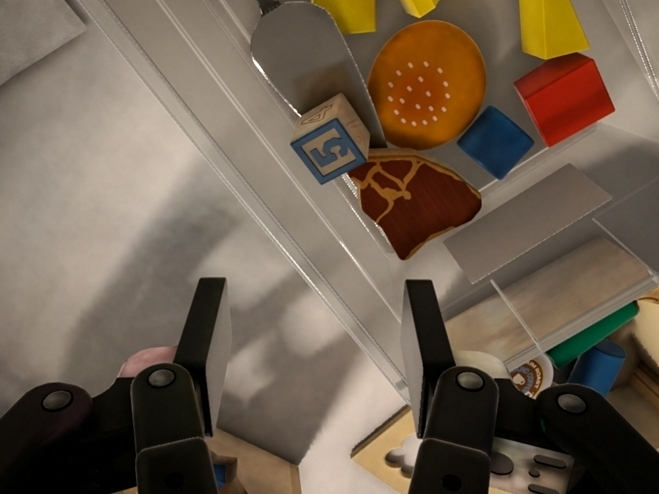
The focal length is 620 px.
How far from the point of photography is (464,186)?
0.359m

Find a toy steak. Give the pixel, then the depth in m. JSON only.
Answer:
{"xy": [409, 185], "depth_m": 0.351}

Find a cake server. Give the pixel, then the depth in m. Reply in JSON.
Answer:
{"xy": [282, 43], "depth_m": 0.317}

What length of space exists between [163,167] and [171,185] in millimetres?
12

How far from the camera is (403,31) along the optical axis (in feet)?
1.065

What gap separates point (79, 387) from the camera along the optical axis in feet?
0.392

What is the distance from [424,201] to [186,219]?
14.1 cm

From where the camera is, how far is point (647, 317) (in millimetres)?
397

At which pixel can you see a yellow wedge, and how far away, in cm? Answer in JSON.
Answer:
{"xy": [560, 32], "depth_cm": 31.4}

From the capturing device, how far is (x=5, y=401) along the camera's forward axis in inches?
15.97

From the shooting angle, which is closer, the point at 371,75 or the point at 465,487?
the point at 465,487

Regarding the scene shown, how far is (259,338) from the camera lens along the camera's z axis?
1.346ft

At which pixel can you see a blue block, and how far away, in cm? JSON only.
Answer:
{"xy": [486, 144], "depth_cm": 33.9}

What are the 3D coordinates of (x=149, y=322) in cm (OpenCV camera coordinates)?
(-11.6, 4.8, 39.4)

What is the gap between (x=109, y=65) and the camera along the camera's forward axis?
0.323m

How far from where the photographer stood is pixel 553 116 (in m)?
0.333

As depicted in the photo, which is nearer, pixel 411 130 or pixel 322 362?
pixel 411 130

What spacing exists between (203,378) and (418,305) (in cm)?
5.4

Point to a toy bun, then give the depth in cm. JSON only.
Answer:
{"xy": [435, 108], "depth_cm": 33.7}

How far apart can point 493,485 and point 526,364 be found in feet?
0.891

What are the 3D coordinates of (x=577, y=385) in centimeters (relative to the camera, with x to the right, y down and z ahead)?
(4.9, 2.7, 12.2)

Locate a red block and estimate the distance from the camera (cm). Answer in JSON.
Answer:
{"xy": [550, 103], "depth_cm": 32.9}

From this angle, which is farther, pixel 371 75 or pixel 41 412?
pixel 371 75
